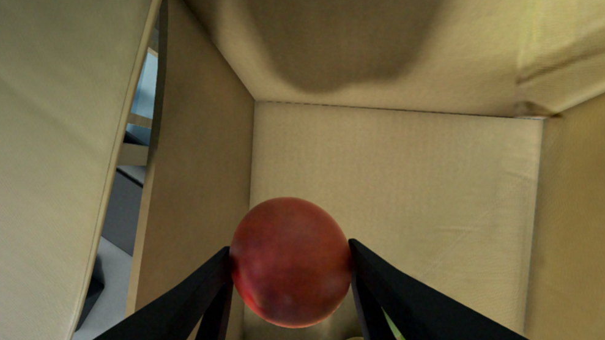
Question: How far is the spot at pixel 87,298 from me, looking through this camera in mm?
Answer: 530 mm.

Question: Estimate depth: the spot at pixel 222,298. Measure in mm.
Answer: 94 mm.

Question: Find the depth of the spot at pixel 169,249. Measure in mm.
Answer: 142 mm.

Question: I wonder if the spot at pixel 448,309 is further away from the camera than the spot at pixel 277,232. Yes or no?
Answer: No.

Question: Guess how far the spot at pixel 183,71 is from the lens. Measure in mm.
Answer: 138 mm.

